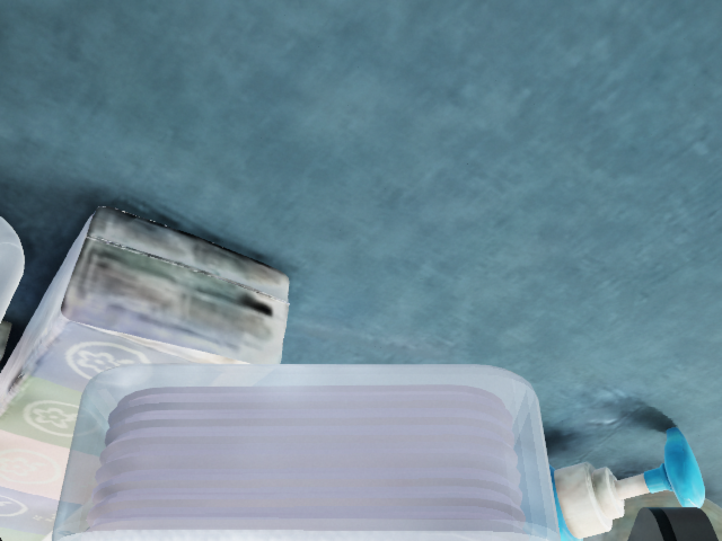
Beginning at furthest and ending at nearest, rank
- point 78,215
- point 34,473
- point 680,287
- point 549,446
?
point 549,446 > point 34,473 > point 680,287 > point 78,215

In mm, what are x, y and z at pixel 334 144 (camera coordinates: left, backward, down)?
(9, -253, -42)

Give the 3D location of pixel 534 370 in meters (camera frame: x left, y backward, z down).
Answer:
(-0.083, -0.363, 0.048)

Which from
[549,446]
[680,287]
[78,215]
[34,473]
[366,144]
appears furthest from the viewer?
[549,446]

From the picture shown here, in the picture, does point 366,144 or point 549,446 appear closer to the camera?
point 366,144

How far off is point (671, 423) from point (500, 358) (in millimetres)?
119

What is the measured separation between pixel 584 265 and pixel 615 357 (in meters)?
0.07

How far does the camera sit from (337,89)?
0.24 metres

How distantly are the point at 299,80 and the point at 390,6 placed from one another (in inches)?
1.47

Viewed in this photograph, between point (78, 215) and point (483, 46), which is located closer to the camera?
point (483, 46)

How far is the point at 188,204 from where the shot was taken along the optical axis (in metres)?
0.28

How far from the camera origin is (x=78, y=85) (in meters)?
0.23

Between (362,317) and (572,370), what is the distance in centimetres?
11.0

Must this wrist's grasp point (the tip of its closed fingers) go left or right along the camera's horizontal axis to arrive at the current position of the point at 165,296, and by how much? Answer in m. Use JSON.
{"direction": "left", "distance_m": 0.062}

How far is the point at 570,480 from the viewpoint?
0.39 metres

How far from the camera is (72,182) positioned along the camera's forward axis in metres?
0.27

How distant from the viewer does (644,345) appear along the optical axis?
34.7cm

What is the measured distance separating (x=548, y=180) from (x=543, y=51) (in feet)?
0.18

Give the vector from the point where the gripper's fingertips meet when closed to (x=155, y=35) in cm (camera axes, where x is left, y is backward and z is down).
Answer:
(5.4, -11.3, -10.2)

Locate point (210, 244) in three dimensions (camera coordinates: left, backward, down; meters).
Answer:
(0.058, -0.290, -0.010)

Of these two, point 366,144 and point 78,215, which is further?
point 78,215

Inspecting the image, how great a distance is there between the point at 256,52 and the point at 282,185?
5.5 cm

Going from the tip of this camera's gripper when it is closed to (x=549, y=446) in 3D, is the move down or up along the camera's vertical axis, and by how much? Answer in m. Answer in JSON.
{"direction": "down", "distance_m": 0.066}

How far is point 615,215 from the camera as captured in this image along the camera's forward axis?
28.0 cm

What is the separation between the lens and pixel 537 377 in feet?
1.21

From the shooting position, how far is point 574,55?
0.23 m

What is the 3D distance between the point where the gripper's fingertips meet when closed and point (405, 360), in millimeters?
250
